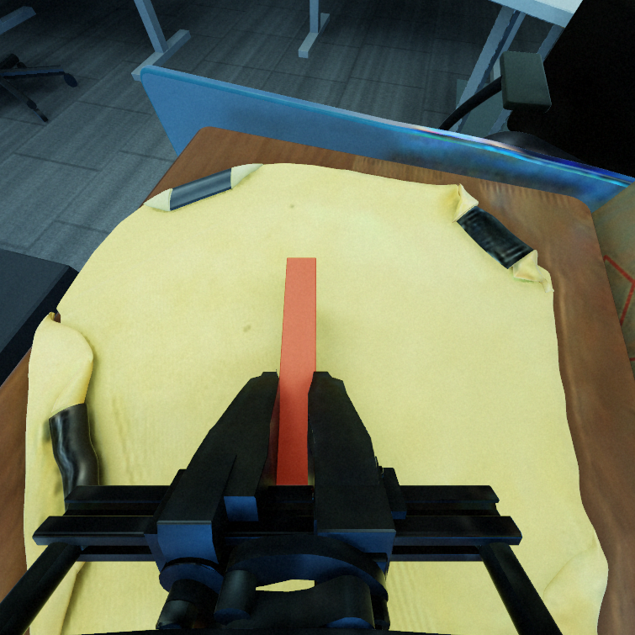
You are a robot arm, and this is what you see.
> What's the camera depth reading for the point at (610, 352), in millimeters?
about 143 millimetres
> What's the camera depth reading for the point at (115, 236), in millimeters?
about 168 millimetres
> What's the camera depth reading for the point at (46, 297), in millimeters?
about 225 millimetres
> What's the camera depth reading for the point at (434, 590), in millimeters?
about 99 millimetres
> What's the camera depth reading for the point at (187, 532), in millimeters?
about 43 millimetres
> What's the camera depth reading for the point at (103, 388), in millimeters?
about 128 millimetres
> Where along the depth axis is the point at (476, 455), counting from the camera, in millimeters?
about 119 millimetres
